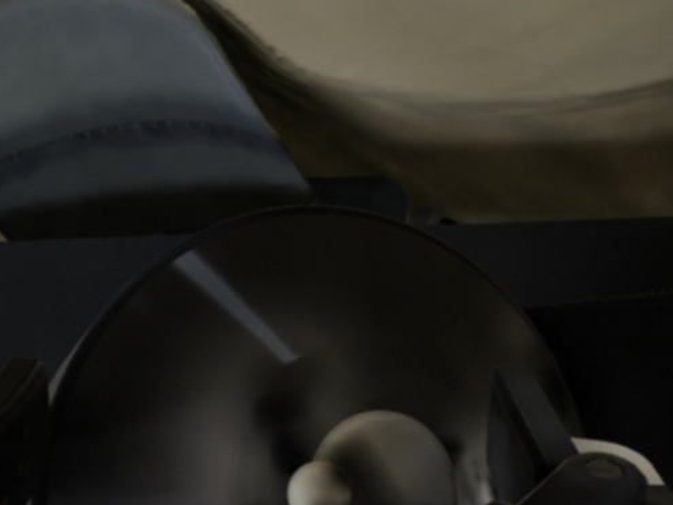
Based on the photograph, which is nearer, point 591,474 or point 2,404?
point 591,474

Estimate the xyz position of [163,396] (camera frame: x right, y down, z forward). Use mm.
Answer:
(-36, 30, 176)

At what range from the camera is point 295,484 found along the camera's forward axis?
164mm

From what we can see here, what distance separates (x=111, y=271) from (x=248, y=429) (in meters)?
0.610

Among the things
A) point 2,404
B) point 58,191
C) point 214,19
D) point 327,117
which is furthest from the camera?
point 58,191

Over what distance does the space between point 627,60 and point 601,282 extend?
139mm

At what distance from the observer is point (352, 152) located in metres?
1.113

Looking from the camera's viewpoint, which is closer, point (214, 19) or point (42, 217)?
point (214, 19)

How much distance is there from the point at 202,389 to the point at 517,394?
0.215ft

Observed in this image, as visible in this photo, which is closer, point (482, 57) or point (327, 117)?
point (482, 57)

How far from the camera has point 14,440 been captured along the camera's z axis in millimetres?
143

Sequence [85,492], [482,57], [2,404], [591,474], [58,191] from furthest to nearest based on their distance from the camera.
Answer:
1. [58,191]
2. [482,57]
3. [85,492]
4. [2,404]
5. [591,474]

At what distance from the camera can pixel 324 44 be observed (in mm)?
638

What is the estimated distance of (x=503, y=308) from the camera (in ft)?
0.731

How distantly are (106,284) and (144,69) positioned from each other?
22.1 cm

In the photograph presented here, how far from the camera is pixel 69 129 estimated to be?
3.080 ft

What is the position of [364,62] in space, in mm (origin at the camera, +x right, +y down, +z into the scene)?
(21, -143, 634)

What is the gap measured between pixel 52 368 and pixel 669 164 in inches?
24.69

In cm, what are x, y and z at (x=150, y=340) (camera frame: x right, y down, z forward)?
(-4.0, 1.9, 18.1)

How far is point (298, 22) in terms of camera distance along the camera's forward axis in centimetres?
62.1

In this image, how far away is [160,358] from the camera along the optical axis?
17.9 centimetres

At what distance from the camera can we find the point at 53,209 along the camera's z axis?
3.386 feet

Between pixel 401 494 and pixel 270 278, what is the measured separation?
0.055m
